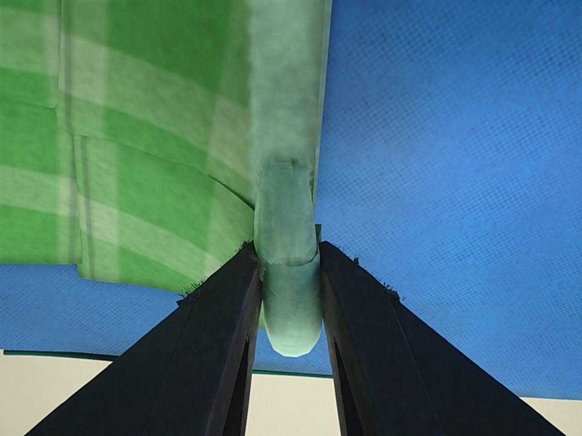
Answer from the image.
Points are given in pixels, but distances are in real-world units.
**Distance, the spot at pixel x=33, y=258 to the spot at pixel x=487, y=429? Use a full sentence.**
The vector from the spot at pixel x=33, y=258 to the spot at pixel x=487, y=429 has a length of 14.7 cm.

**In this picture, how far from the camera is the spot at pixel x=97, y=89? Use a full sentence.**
Relative to the camera, the spot at pixel x=97, y=89 sits at a depth of 14.4 cm.

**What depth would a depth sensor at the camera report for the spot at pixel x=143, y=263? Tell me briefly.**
The spot at pixel x=143, y=263 sits 17.7 cm from the camera.

